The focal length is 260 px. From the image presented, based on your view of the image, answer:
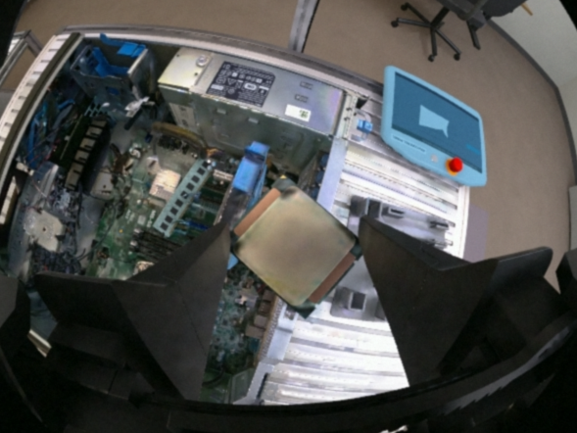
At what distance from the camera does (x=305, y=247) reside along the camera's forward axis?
0.371 ft

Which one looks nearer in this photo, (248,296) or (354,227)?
(248,296)

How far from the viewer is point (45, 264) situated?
0.277 m

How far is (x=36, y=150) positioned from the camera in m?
0.237

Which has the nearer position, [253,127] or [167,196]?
[253,127]

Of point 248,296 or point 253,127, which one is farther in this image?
point 253,127

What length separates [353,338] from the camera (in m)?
0.400

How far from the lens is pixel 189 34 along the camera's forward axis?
444 millimetres

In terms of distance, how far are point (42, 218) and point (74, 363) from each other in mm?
373

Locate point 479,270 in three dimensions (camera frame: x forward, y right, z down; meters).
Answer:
(0.044, 0.042, 0.012)

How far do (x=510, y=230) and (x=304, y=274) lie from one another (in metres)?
1.963

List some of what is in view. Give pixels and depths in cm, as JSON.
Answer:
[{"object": "ram stick", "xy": [173, 215], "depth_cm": 35.7}, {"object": "teach pendant", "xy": [427, 131], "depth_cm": 44.9}, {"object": "cpu chip", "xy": [308, 240], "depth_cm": 11.4}]

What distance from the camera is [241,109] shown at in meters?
0.253

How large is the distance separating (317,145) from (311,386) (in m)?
0.394

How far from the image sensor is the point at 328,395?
0.378 meters

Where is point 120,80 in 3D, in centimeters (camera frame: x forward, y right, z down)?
(23.9, -20.9, -16.9)

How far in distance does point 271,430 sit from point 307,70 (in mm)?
543

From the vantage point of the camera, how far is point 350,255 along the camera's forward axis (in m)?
0.115
